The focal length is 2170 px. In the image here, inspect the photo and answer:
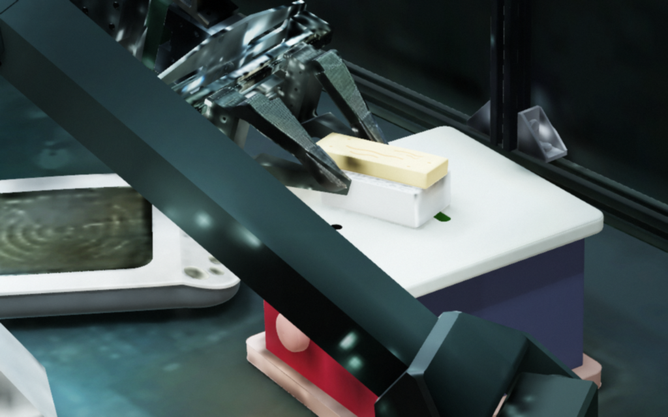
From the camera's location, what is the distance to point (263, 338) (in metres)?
1.262

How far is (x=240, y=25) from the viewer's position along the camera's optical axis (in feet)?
3.974

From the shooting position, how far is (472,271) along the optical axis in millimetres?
1135

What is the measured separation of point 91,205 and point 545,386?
0.565 meters

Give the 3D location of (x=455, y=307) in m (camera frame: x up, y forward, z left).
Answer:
(-0.053, 1.152, -0.064)

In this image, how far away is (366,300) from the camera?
2.753 ft

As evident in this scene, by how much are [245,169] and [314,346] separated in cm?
36.5

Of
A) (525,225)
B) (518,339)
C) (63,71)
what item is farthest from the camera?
(525,225)

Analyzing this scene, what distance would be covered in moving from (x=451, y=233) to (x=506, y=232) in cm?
2.9

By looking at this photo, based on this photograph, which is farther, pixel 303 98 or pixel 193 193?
pixel 303 98

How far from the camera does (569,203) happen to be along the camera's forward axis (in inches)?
46.91

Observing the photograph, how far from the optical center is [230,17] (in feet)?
3.983

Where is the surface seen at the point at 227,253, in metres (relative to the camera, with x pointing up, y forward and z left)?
(-0.017, 0.831, 0.041)

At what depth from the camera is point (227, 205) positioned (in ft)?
2.710

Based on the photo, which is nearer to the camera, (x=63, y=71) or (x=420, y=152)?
(x=63, y=71)

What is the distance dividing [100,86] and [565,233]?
1.321 feet

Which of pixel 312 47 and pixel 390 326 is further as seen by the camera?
pixel 312 47

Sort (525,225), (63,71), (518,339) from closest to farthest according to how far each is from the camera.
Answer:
1. (63,71)
2. (518,339)
3. (525,225)

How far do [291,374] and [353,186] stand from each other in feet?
0.396

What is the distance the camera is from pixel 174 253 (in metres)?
1.318

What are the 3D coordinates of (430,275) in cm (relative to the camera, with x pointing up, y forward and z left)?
(-3.5, 112.1, -5.0)

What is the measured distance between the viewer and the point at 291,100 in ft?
4.073

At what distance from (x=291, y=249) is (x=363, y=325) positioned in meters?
0.040
